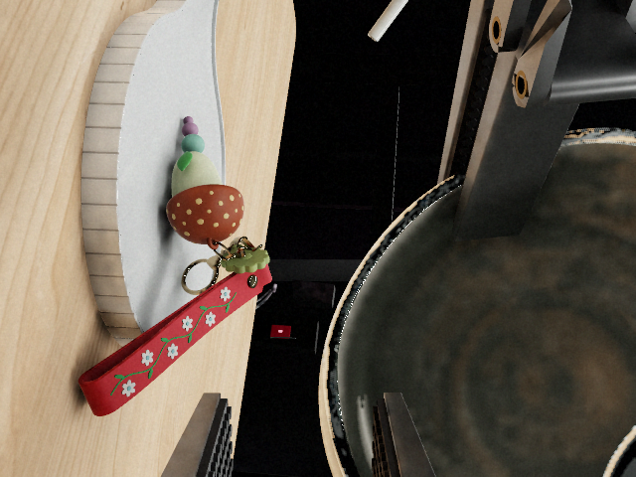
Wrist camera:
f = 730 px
After going 15 inches forward, am I still short of the keychain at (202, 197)? Write 1 for yes and 0 for no. 0
Should the end effector go left or right so it's aligned with the keychain? Pretty sure it's left.
How far past the fingertips, in the pointing direction, is point (28, 350)? Something like 2.6 inches.
fingers to point (186, 85) how far Around 9.2 inches to point (186, 85).
